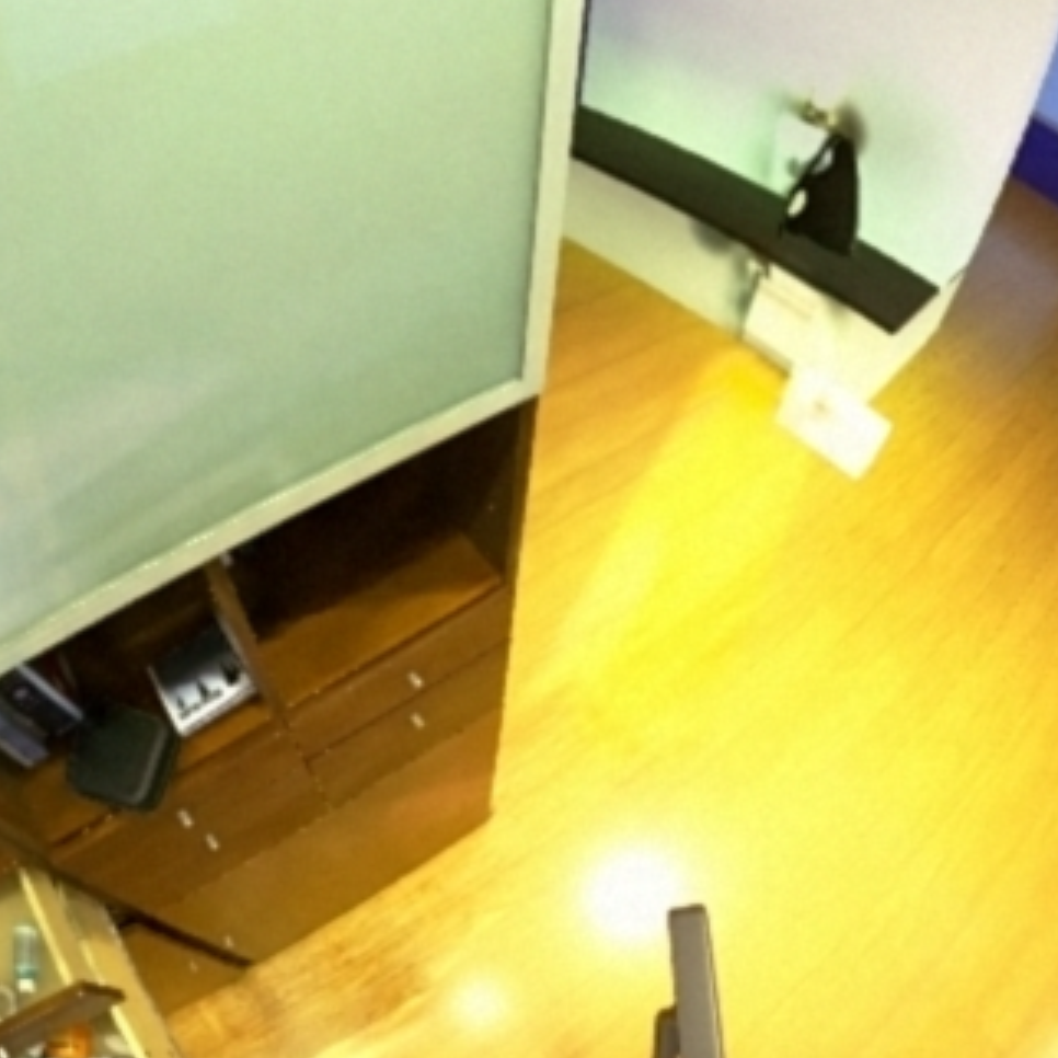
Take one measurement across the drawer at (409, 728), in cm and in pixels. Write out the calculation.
Physical size: about 34.8 cm
Edge pixels: (318, 784), (508, 669)
Size in the image = sqrt((508 - 318)^2 + (784 - 669)^2) = 222 px
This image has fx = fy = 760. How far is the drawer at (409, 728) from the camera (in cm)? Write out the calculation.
Depth = focal length * physical size / size in the image = 760 * 34.8 / 222 = 119.1 cm
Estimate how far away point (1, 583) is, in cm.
48.4
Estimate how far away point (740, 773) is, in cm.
195.6
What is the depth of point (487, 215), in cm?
53.8
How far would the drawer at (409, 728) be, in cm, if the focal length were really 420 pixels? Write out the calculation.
Depth = focal length * physical size / size in the image = 420 * 34.8 / 222 = 65.8 cm
